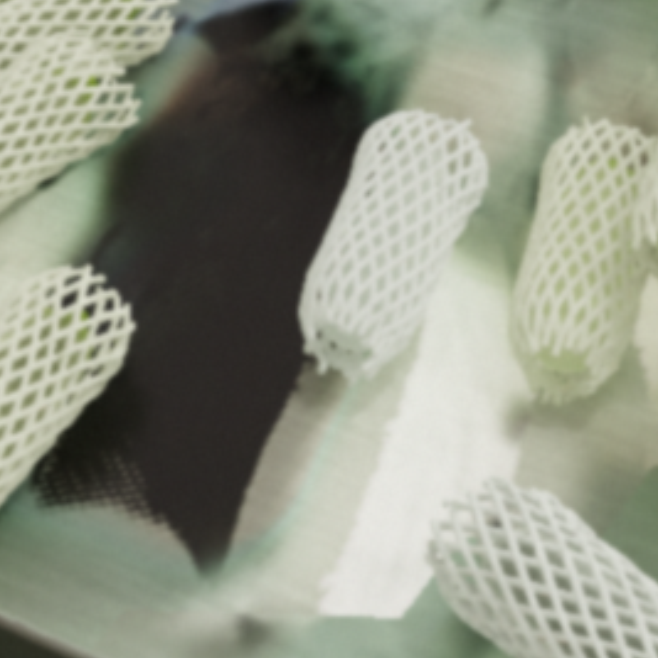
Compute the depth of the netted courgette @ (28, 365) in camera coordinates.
about 1.67 m
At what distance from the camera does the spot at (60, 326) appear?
about 1.72 m
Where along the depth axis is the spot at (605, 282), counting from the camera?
about 1.70 m
